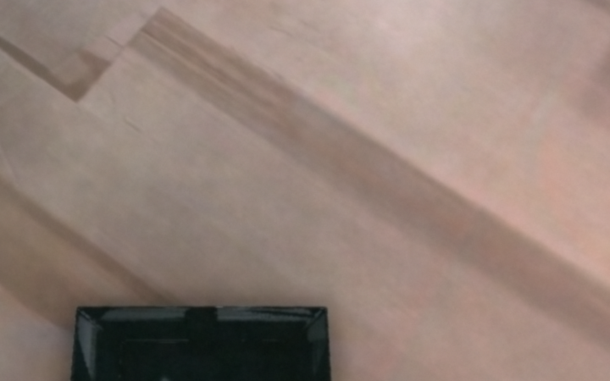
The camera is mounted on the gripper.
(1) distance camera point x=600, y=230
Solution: roughly 146 millimeters
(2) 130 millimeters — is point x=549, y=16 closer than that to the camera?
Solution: no
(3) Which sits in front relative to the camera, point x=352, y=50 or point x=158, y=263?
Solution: point x=158, y=263
